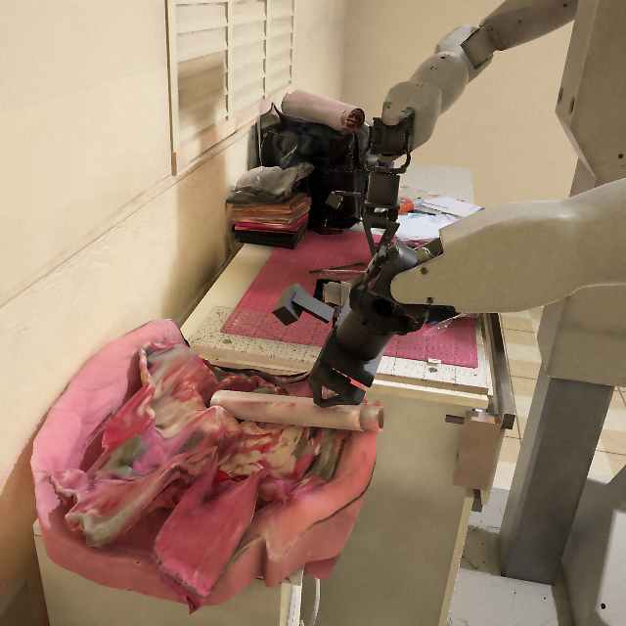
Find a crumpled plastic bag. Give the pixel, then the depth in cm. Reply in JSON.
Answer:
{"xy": [286, 179], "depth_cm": 149.7}

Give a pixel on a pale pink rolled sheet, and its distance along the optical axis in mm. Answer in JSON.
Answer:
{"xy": [279, 406], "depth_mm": 894}

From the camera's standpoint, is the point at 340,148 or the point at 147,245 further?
the point at 340,148

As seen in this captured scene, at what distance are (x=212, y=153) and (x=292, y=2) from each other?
2.583 feet

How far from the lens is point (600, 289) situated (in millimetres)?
1163

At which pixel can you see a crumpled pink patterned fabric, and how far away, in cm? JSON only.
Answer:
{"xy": [236, 474], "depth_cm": 82.8}

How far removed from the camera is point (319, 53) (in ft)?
8.051

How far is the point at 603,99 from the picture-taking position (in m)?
1.031

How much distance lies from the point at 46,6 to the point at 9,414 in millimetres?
470

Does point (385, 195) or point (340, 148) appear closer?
point (385, 195)

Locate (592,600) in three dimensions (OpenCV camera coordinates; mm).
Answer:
(572, 588, 1346)

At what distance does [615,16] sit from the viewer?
980 mm

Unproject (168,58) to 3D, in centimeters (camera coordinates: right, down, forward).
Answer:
(-23.9, -42.2, 108.8)

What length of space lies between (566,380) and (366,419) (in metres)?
0.609

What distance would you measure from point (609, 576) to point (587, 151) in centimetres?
86.7

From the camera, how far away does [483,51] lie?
56.40 inches

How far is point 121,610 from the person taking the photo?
0.839 metres

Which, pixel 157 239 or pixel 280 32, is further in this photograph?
pixel 280 32

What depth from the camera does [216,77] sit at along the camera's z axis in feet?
4.419

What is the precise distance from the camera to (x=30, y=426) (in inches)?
32.52
